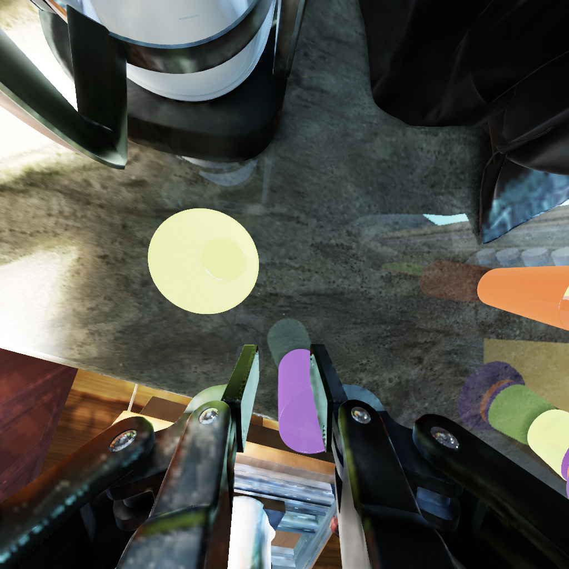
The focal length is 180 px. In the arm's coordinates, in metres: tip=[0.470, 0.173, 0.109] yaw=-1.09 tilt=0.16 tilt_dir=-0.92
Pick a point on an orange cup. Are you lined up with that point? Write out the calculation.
Orange cup: pixel (540, 302)
Where the gripper would land: (268, 298)
Gap right in the picture ≈ 0.312 m
Gap up in the picture ≈ 0.001 m
Picture right, in the arm's axes = (cos(yaw), sin(yaw)) = (cos(-1.09), sin(-1.09)) = (0.462, -0.887)
Picture up, in the arm's axes = (-sin(yaw), cos(yaw)) = (0.887, 0.462)
Move = gap right × picture right + gap up × picture up = 0.312 × (0.462, -0.887) + 0.001 × (0.887, 0.462) = (0.145, -0.276) m
Goal = tip + move = (0.470, 0.173) + (0.145, -0.276) = (0.615, -0.103) m
Length of the move = √(0.145² + (-0.276)²) = 0.312 m
Lined up (within 0.02 m)? 0.312 ≥ 0.02, so no
